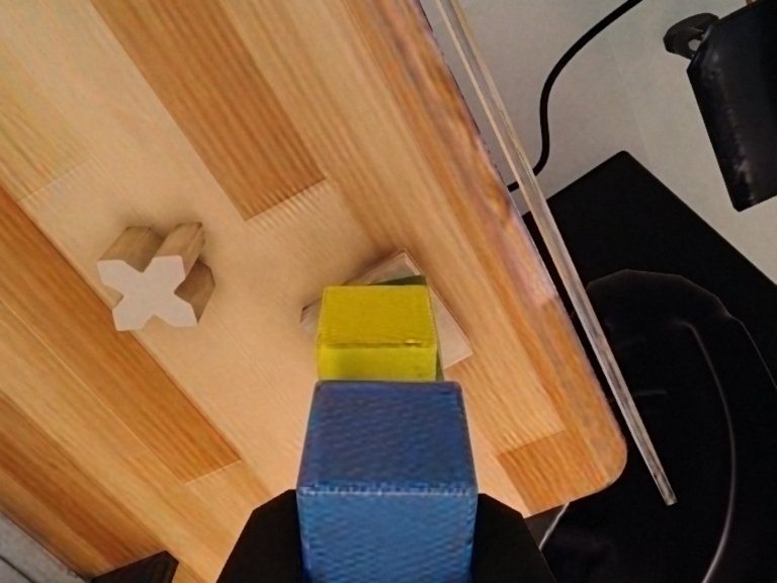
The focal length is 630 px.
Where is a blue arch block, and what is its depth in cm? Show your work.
Location: (409, 469)
Opposite edges: (297, 481), (477, 481)
Apparent size = 477 - 297 = 180 px
Real size ≈ 2.9 cm
Depth = focal length * real size / apparent size = 630 * 2.9 / 180 = 10.2 cm
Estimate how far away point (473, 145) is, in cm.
19.3
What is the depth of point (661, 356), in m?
0.44
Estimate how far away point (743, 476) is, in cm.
34.2
